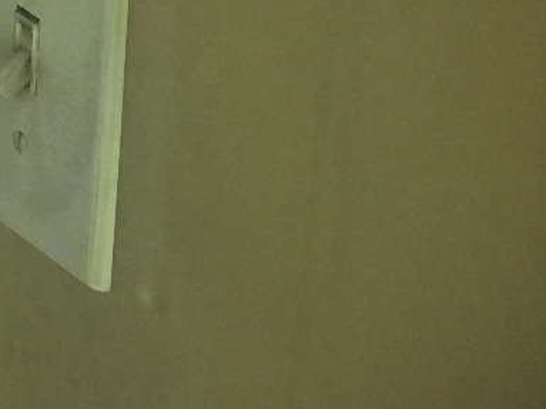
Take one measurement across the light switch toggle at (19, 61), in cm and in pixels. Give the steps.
Real span: about 1.7 cm
Edges: (0, 93), (32, 42)
Span in the image = sqrt((32 - 0)^2 + (93 - 42)^2) = 60 px
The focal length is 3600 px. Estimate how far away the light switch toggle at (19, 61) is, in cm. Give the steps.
Distance from the camera = focal length * real span / span in the image = 3600 * 1.7 / 60 = 102.0 cm
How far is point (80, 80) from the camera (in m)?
1.019
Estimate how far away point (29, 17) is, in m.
1.034
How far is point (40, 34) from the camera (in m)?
1.033
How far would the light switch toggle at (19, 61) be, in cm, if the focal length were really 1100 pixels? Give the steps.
Distance from the camera = focal length * real span / span in the image = 1100 * 1.7 / 60 = 31.2 cm
